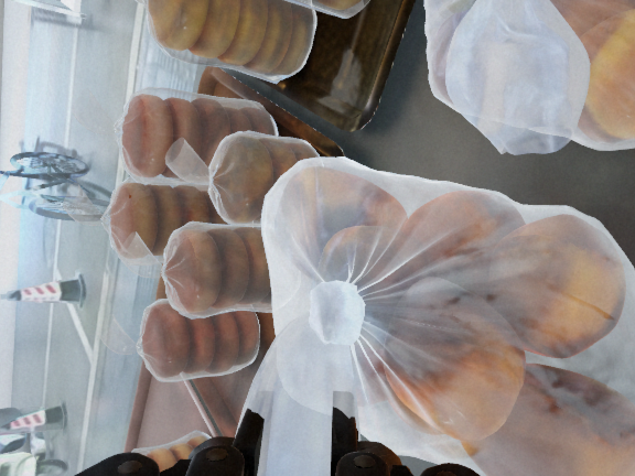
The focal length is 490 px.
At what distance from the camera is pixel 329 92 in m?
0.439

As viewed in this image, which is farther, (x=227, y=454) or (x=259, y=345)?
(x=259, y=345)

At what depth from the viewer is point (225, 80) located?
56.2 cm

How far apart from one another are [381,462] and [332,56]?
0.385 metres

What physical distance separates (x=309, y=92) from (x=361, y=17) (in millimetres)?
79

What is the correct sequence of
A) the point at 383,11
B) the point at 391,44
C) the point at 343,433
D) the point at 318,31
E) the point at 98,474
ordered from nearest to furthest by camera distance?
the point at 98,474 → the point at 343,433 → the point at 391,44 → the point at 383,11 → the point at 318,31

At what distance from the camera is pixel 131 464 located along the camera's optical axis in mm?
110

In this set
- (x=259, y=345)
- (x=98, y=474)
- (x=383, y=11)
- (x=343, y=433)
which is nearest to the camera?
(x=98, y=474)

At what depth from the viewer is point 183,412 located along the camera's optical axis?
0.703 m

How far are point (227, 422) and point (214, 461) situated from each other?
0.507 m

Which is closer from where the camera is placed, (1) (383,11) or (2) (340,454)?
(2) (340,454)

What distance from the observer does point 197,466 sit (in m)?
0.111

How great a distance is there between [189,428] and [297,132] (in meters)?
0.458

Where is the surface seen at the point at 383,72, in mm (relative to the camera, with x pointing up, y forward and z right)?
(125, 369, 50)

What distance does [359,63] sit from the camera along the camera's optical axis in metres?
0.408

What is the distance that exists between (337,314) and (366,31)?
316mm

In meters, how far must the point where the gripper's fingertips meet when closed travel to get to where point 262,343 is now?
0.381

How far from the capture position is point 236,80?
54.3cm

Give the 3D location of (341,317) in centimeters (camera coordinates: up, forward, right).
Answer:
(-2.5, 15.3, 0.7)

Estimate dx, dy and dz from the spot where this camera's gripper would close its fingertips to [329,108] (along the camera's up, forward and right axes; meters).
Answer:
(0.171, 0.259, 0.015)

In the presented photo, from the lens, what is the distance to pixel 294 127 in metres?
0.458

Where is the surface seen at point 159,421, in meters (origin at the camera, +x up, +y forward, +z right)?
(-0.289, 0.777, -0.249)

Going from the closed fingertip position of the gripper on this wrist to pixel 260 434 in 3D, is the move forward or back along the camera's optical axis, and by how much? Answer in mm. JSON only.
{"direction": "back", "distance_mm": 28}

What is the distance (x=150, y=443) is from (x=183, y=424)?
152mm

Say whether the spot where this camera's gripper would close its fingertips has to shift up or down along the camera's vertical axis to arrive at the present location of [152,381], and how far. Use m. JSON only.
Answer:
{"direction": "down", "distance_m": 0.173}

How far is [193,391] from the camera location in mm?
645
